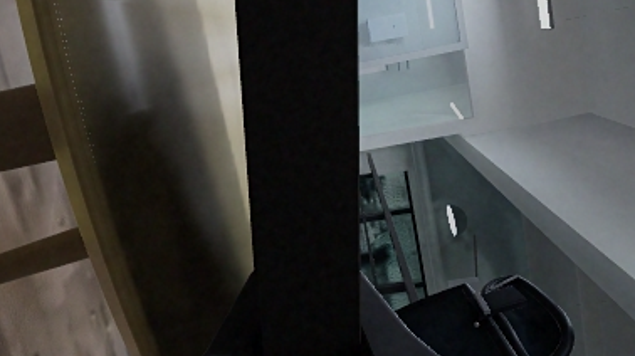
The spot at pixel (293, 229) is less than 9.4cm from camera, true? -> Yep
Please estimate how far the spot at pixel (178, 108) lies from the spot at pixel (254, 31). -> 12cm
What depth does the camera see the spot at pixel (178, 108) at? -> 17cm
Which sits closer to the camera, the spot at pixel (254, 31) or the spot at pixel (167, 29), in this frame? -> The spot at pixel (254, 31)
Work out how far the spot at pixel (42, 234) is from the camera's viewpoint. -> 120cm
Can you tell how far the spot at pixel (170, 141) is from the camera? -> 16cm
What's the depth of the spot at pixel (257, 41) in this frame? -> 6cm
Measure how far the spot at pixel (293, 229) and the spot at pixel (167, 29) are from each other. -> 13cm
